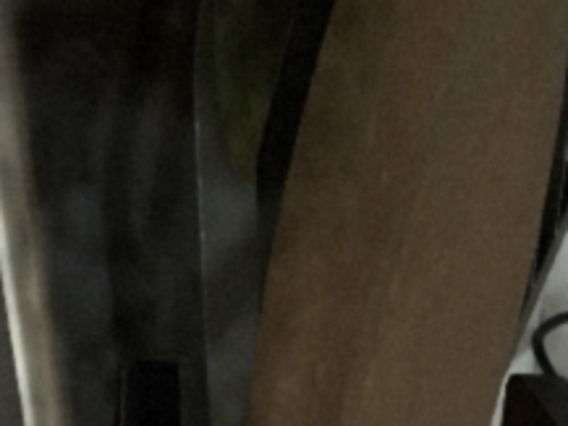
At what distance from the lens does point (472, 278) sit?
26.5 cm

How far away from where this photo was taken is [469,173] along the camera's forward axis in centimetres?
24.0

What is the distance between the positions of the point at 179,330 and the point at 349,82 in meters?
0.101

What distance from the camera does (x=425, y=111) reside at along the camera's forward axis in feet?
0.650

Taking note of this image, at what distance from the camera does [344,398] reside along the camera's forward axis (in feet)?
0.611

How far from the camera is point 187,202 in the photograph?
0.248 metres

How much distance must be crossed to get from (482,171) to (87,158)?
0.273 ft

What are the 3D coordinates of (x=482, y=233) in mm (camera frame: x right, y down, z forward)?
(40, 4, 266)

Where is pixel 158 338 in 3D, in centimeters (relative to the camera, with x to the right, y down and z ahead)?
(-2.4, 2.4, 24.7)

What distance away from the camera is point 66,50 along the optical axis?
0.632ft

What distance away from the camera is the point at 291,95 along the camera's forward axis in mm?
212

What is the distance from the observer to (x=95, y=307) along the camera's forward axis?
0.715 feet

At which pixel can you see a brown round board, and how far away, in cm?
[414,233], 20.8 cm
